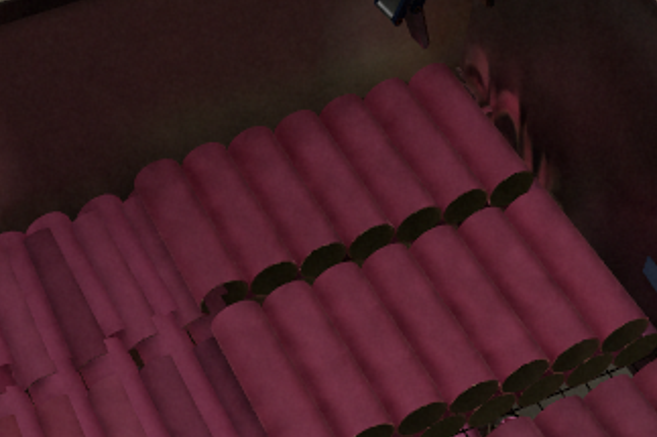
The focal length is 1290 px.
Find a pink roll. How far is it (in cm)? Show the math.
Location: (535, 389)
Opposite edges: (518, 404), (563, 373)
Apparent size = √((563 - 518)² + (404 - 373)²) = 55 px
Real size ≈ 5.2 cm
Depth = focal length · real size / apparent size = 1290 · 5.2 / 55 = 122.0 cm
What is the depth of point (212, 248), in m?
1.269
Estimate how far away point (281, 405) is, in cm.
116.1
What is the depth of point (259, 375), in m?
1.183
